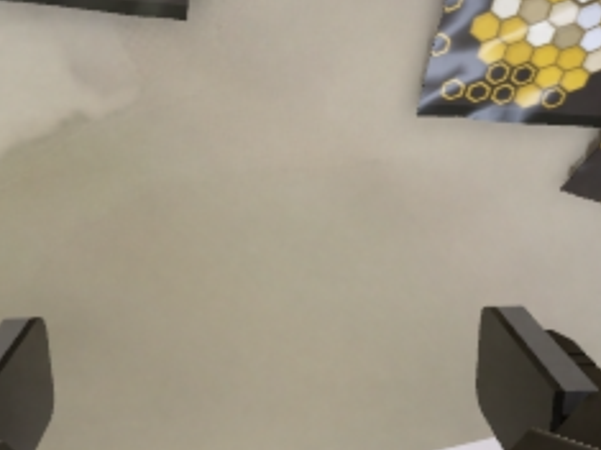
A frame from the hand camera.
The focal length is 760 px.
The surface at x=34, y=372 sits 0.137 m from the camera.
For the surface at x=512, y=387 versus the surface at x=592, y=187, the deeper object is the surface at x=592, y=187.
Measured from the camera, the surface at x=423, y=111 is 0.245 m away.
